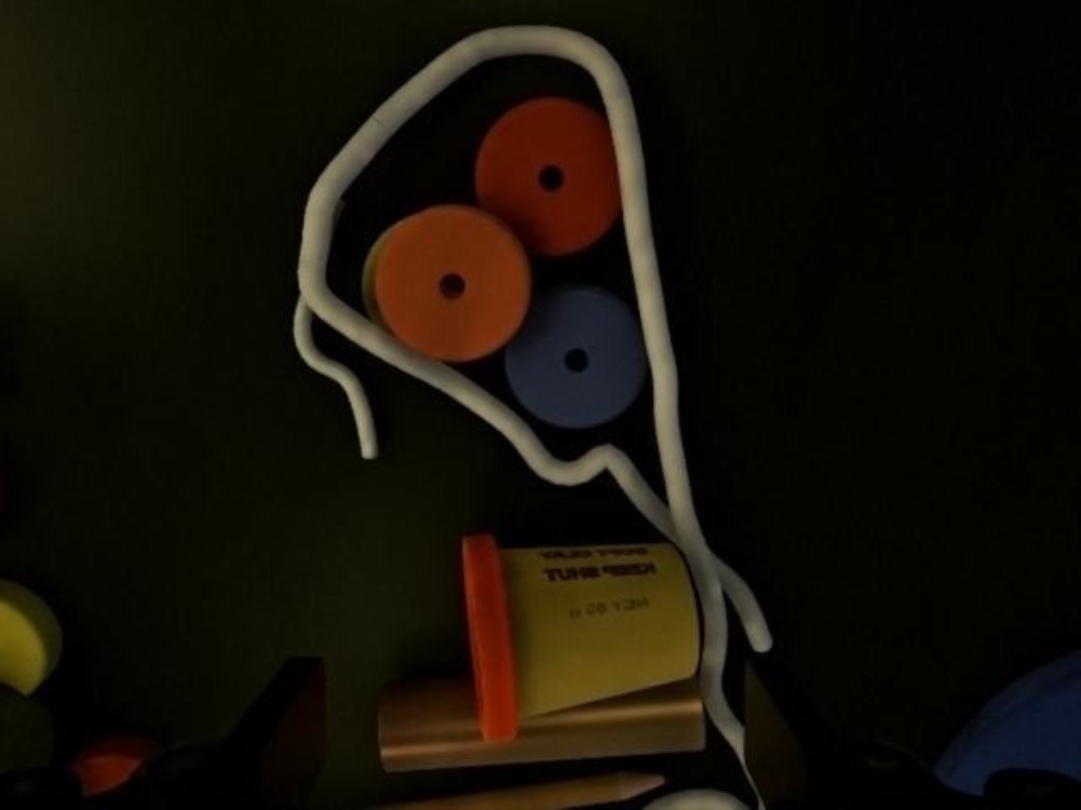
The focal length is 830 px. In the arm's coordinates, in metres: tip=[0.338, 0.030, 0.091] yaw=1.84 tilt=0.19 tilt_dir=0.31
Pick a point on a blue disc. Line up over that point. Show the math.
Blue disc: at (553, 319)
Spot straight below the gripper: (535, 614)
Gap right in the image ≈ 0.004 m
Gap up in the image ≈ 0.065 m
Image right, in the arm's axes = (cos(yaw), sin(yaw)) = (cos(1.84), sin(1.84)) = (-0.266, 0.964)
Image up, in the arm's axes = (-sin(yaw), cos(yaw)) = (-0.964, -0.266)
Move = gap right * image right + gap up * image up = 0.004 * (-0.266, 0.964) + 0.065 * (-0.964, -0.266) = (-0.064, -0.013) m
Target = tip + move = (0.338, 0.030) + (-0.064, -0.013) = (0.274, 0.017) m
Length of the move = sqrt((-0.064)^2 + (-0.013)^2) = 0.065 m
Lined up to begin with (within 0.02 m)? 0.065 >= 0.02, so no
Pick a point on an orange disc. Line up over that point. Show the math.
Orange disc: at (478, 306)
Spot straight below the gripper: (535, 614)
Gap right in the image ≈ -0.014 m
Gap up in the image ≈ 0.070 m
Image right, in the arm's axes = (cos(yaw), sin(yaw)) = (cos(1.84), sin(1.84)) = (-0.266, 0.964)
Image up, in the arm's axes = (-sin(yaw), cos(yaw)) = (-0.964, -0.266)
Move = gap right * image right + gap up * image up = -0.014 * (-0.266, 0.964) + 0.070 * (-0.964, -0.266) = (-0.064, -0.032) m
Target = tip + move = (0.338, 0.030) + (-0.064, -0.032) = (0.274, -0.002) m
Length of the move = sqrt((-0.064)^2 + (-0.032)^2) = 0.072 m
Lined up to begin with (within 0.02 m)? 0.072 >= 0.02, so no
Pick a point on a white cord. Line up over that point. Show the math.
White cord: at (710, 583)
Spot straight below the gripper: (535, 614)
Gap right in the image ≈ 0.046 m
Gap up in the image ≈ -0.003 m
Image right, in the arm's axes = (cos(yaw), sin(yaw)) = (cos(1.84), sin(1.84)) = (-0.266, 0.964)
Image up, in the arm's axes = (-sin(yaw), cos(yaw)) = (-0.964, -0.266)
Move = gap right * image right + gap up * image up = 0.046 * (-0.266, 0.964) + (-0.003) * (-0.964, -0.266) = (-0.009, 0.045) m
Target = tip + move = (0.338, 0.030) + (-0.009, 0.045) = (0.329, 0.075) m
Length of the move = sqrt((-0.009)^2 + 0.045^2) = 0.046 m
Lined up to begin with (within 0.02 m)? 0.046 >= 0.02, so no
